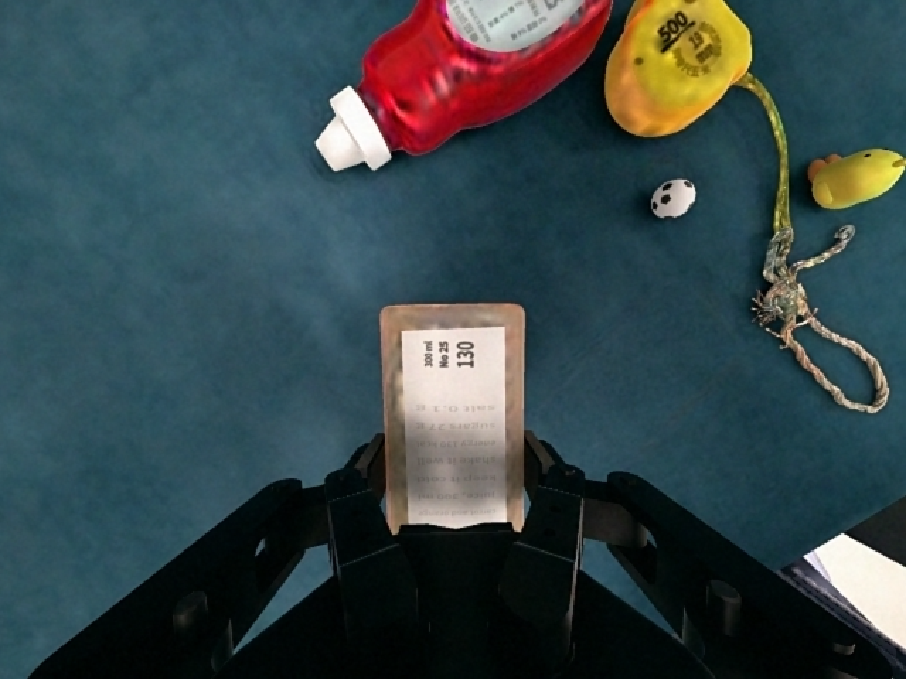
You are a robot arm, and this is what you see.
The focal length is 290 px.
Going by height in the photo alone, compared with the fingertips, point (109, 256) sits higher.
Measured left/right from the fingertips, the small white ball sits 14 centimetres to the right.
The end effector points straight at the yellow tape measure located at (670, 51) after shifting 12 centimetres to the right and 21 centimetres up.
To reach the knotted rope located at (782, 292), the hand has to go right.
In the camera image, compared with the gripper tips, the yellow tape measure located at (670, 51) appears higher.
